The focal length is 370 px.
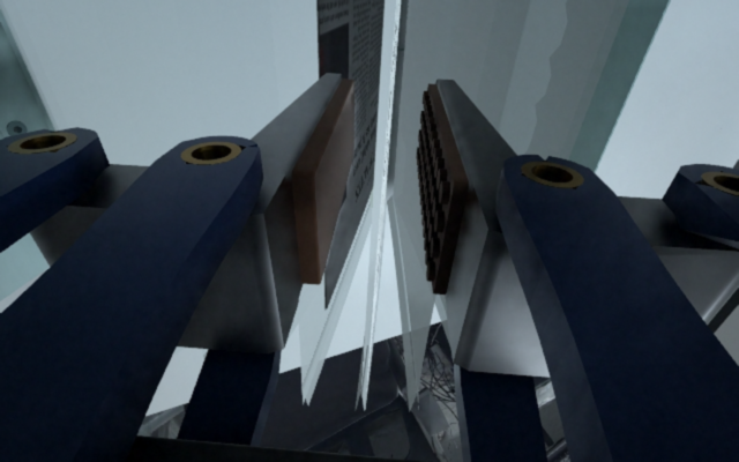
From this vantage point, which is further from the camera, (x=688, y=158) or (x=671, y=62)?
(x=688, y=158)

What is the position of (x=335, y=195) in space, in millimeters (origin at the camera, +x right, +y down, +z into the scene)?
(-6, -7, 70)

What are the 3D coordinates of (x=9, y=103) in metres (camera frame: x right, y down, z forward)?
(-0.229, -0.081, 0.236)

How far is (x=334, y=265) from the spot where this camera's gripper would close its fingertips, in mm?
132

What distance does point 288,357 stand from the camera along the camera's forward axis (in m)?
0.490

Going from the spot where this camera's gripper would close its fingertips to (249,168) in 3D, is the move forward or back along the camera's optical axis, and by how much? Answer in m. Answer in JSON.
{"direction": "back", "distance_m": 0.059}

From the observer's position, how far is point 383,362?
40.77 inches

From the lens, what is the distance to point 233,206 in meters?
0.033

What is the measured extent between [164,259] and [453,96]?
2.71 inches

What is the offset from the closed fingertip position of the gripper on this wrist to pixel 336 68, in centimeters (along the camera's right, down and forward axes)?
(-1.9, -4.3, 6.5)

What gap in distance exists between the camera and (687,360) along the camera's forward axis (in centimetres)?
2.0

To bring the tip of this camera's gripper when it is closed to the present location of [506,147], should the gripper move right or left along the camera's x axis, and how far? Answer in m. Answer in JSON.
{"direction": "right", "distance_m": 0.016}

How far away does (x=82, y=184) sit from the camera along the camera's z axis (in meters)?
0.039

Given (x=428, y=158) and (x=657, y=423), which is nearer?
(x=657, y=423)

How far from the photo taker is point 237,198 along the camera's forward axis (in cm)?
3.3

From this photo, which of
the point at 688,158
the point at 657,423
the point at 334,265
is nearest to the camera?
the point at 657,423

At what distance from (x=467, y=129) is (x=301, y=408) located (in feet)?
3.608

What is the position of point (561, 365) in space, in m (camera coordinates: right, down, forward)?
(0.011, 0.008, 0.022)

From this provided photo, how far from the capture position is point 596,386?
18 millimetres

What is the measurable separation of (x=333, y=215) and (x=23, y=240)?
0.991 feet

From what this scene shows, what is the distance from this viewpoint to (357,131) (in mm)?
226

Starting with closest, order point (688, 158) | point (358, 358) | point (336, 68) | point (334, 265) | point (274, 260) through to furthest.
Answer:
point (274, 260)
point (336, 68)
point (334, 265)
point (688, 158)
point (358, 358)

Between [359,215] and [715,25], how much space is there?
48.7 cm

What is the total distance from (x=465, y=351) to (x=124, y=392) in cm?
3.9

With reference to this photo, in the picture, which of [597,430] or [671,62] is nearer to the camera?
[597,430]

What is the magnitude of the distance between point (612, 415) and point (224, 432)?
4.0 cm

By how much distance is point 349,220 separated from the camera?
0.242 metres
